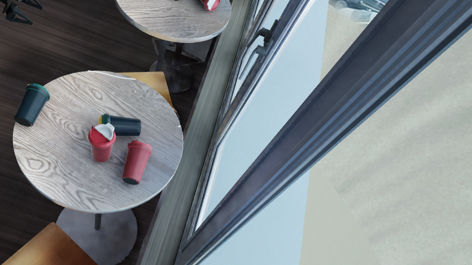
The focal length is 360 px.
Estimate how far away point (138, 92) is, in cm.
146.0
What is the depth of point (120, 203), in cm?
121.2
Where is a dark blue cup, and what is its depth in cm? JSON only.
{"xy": [34, 100], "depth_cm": 124.6}
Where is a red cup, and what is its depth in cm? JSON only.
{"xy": [134, 154], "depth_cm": 122.9}
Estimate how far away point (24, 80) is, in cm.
263.1
